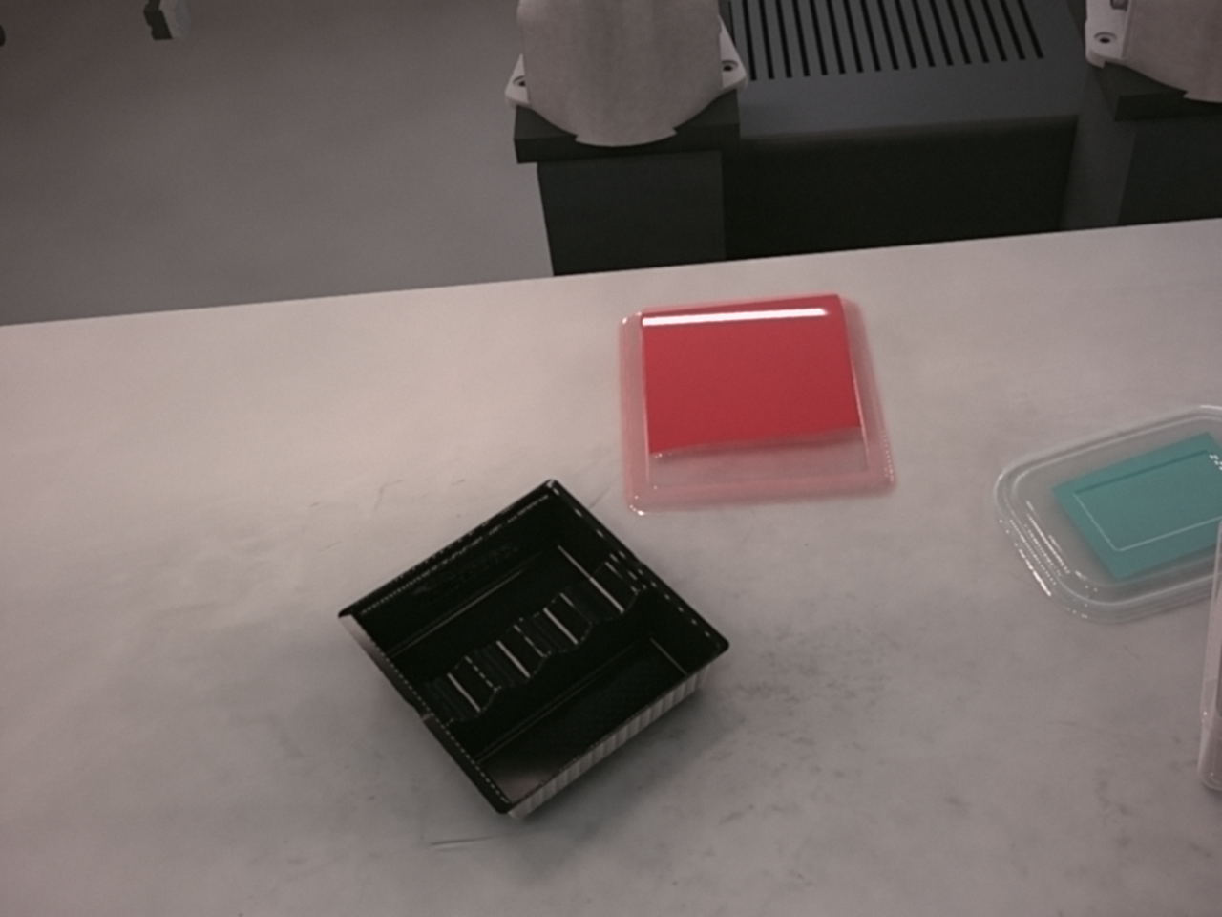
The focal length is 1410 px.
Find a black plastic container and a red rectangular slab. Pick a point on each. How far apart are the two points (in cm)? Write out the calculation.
Black plastic container: pixel (505, 625), depth ≈ 78.8 cm
Red rectangular slab: pixel (723, 393), depth ≈ 85.6 cm
Gap in the image plane ≈ 18.3 cm
Depth gap = 85.6 - 78.8 = 6.8 cm
Distance = sqrt(gap in the image plane^2 + depth gap^2) = sqrt(18.3^2 + 6.8^2) = 19.5 cm
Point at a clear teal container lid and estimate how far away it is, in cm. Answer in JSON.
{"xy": [1112, 499], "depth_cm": 79.8}
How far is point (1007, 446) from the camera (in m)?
0.84
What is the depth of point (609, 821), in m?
0.70
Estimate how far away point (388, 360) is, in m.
0.94
